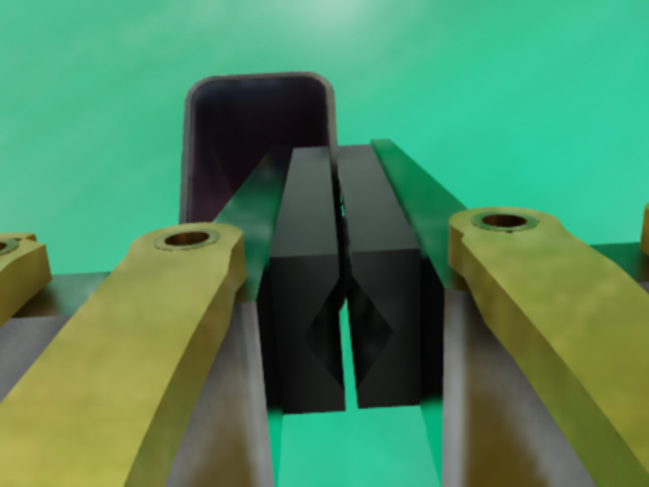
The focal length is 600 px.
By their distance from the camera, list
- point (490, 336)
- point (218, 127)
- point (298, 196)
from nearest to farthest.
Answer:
point (490, 336)
point (298, 196)
point (218, 127)

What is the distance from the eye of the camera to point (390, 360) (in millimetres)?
69

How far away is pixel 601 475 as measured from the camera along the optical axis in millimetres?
27

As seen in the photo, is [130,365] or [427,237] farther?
[427,237]

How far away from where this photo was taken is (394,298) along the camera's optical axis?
0.218 ft

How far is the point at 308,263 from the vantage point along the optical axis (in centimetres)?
6.5

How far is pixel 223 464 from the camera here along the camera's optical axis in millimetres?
56

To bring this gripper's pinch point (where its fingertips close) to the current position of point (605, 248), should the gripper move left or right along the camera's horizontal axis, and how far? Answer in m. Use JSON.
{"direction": "right", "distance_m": 0.026}

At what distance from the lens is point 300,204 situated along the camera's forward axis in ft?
0.276

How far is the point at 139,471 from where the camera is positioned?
0.026 m

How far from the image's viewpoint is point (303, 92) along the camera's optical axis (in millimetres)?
127

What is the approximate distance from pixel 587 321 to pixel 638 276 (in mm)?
21

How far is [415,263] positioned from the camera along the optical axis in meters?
0.065

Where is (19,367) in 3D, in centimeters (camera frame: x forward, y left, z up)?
(5.2, 2.7, -1.1)

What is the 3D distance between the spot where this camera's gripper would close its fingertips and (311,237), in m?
0.060

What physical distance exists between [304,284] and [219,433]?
0.018m

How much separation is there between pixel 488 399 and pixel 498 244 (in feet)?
0.052

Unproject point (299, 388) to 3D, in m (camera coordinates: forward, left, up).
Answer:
(0.070, 0.003, -0.017)

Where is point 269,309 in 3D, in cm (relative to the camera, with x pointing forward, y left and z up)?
(6.2, 0.6, -0.7)

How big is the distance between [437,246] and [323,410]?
0.080 ft

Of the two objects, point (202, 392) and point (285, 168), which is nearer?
point (202, 392)

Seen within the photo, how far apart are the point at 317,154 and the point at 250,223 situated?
4.9cm

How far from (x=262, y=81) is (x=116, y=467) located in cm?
10.7

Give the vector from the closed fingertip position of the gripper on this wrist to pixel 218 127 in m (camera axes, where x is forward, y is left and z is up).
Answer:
(0.008, 0.026, 0.016)

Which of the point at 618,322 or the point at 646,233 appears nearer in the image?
the point at 618,322

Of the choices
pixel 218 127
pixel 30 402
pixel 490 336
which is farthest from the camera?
pixel 218 127
